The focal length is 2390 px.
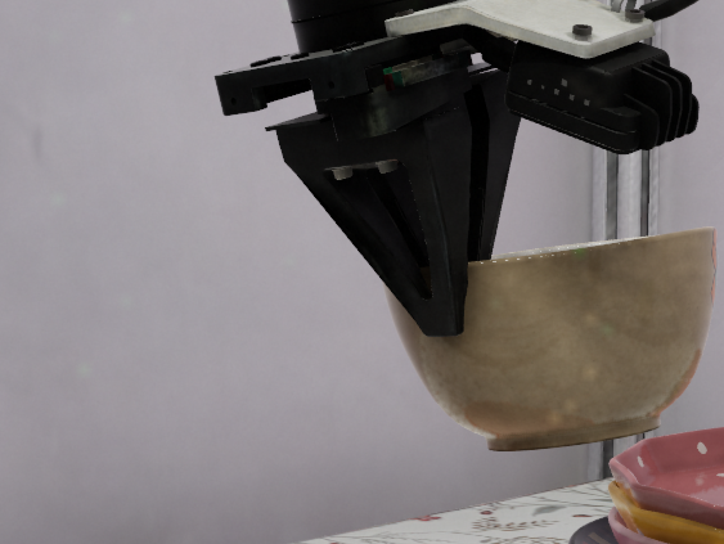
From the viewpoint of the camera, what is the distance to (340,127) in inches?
29.04

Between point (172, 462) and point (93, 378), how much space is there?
7.1cm

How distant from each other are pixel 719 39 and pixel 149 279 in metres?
0.410

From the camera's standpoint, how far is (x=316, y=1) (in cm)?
75.5

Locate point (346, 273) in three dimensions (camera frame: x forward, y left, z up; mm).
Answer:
(1301, 8, -1)

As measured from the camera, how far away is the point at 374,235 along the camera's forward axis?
78.6 cm

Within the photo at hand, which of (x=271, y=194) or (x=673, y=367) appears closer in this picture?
(x=673, y=367)

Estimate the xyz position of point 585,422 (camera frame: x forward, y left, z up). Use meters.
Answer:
(0.793, -0.074, -0.050)

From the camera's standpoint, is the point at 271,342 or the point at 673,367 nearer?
the point at 673,367

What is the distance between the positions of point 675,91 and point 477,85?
80 millimetres

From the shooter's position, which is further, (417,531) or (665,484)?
(417,531)

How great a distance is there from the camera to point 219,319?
1234 millimetres

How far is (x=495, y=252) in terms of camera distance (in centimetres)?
139.2

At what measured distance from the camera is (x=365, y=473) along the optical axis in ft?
4.342

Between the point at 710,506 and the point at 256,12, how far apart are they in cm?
40.3

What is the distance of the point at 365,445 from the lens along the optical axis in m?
1.322

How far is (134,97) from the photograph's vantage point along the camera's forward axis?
1182 millimetres
